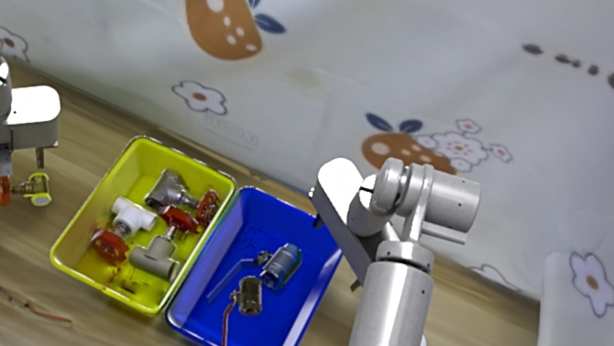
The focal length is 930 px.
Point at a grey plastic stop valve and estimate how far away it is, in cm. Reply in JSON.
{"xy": [157, 254], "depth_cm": 135.9}
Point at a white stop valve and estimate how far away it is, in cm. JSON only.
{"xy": [113, 251], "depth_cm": 135.7}
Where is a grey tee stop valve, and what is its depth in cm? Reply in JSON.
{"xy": [161, 198], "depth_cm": 141.3}
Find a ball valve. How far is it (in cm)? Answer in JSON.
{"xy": [251, 295], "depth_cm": 134.9}
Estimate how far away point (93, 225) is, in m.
1.38
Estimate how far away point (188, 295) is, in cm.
132.2
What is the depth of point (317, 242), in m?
1.41
